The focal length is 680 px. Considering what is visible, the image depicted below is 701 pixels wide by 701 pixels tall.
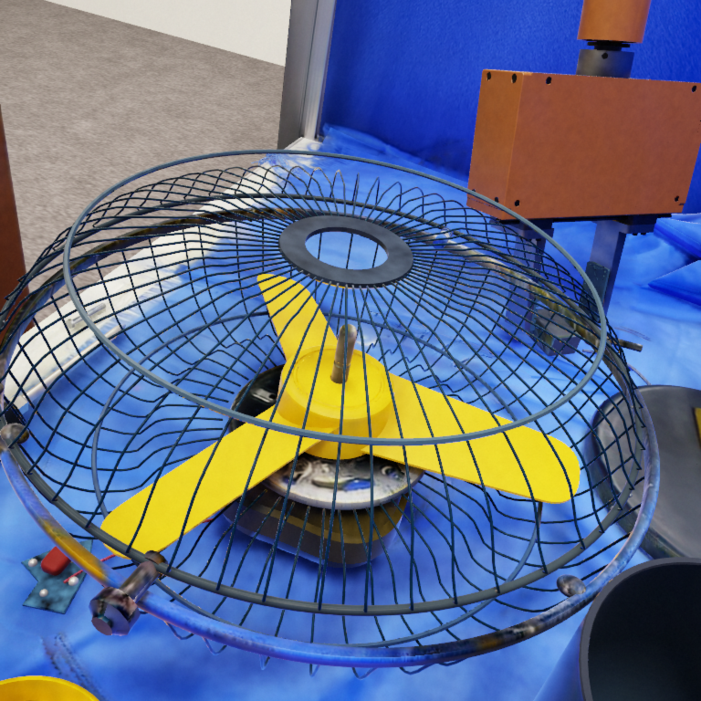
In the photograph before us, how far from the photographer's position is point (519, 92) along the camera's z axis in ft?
1.319

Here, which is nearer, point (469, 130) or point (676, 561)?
point (676, 561)

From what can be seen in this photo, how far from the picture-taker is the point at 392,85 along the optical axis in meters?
0.712

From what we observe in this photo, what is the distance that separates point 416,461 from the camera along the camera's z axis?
0.305m

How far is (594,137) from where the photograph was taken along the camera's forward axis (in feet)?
1.427

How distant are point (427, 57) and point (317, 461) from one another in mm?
520

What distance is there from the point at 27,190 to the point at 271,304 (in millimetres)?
2011

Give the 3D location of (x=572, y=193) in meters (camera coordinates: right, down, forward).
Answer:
(0.145, -0.103, 0.445)

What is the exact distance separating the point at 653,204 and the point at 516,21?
27.0 cm

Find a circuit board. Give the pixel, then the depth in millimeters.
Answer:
(55, 563), 304 millimeters

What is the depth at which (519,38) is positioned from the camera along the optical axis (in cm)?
64.7

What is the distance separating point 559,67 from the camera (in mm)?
649

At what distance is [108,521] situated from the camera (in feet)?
0.844

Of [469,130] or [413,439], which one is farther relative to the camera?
[469,130]

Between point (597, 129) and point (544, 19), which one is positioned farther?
point (544, 19)

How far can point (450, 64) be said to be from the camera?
68.1 cm

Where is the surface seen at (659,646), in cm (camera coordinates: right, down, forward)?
(11.5, 11.0, 25.4)

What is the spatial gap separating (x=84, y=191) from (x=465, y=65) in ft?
5.750
